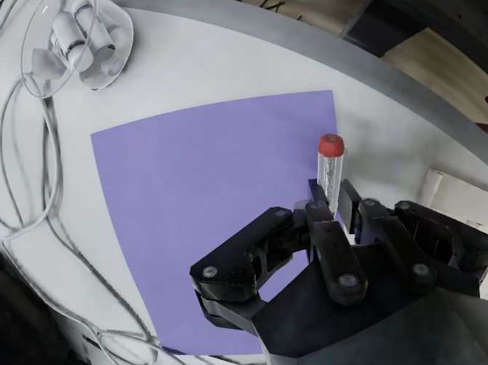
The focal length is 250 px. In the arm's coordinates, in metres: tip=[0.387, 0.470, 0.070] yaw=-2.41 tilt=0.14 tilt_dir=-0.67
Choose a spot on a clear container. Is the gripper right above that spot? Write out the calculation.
Clear container: at (46, 79)
Spot straight below the gripper: (316, 173)
Offset right in the picture ≈ -0.262 m
Offset up in the picture ≈ 0.123 m
Picture right, in the arm's axes = (cos(yaw), sin(yaw)) = (cos(-2.41), sin(-2.41)) = (-0.744, -0.668)
Picture up, in the arm's axes = (-sin(yaw), cos(yaw)) = (0.668, -0.744)
Move = offset right × picture right + offset up × picture up = -0.262 × (-0.744, -0.668) + 0.123 × (0.668, -0.744) = (0.277, 0.084) m
Goal = tip + move = (0.387, 0.470) + (0.277, 0.084) = (0.664, 0.554) m
Distance to move = √(0.277² + 0.084²) = 0.289 m
Lined up (within 0.02 m)? 0.289 ≥ 0.02, so no
